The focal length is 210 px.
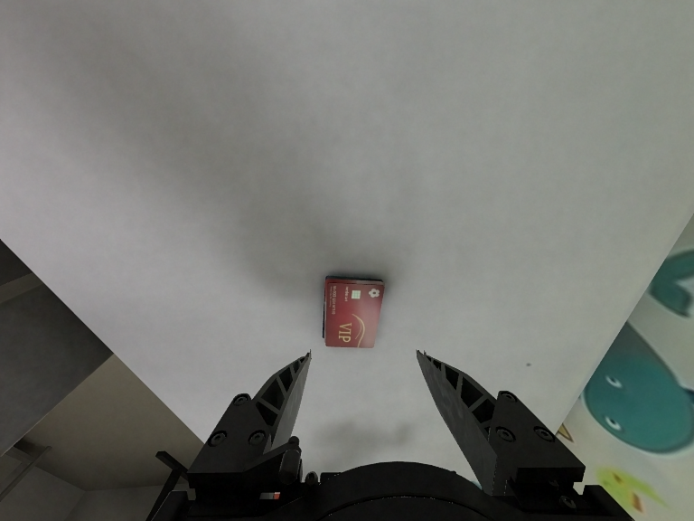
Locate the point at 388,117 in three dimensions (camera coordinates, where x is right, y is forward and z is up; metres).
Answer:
(0.028, 0.148, 0.099)

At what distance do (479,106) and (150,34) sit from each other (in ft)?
0.69

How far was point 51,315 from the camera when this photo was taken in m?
0.24

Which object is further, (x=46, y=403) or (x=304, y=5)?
(x=46, y=403)

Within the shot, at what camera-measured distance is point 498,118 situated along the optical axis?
0.15 metres

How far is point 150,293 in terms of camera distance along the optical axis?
21.7cm

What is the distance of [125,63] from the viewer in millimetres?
133

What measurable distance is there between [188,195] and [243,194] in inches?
1.74

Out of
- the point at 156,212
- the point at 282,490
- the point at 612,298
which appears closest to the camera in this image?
the point at 282,490

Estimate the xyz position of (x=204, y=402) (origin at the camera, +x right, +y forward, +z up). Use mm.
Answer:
(-205, 309, -203)

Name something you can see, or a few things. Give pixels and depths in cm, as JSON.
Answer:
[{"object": "red card", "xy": [353, 305], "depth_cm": 21.1}]

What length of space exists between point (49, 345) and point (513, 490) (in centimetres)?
41.7

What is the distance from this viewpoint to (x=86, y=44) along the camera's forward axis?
0.424 feet

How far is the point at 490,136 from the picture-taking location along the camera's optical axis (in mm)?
155

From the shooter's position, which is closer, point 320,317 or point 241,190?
point 241,190

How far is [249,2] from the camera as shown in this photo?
0.12 meters

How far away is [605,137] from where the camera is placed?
0.16m

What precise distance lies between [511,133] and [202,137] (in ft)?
0.72
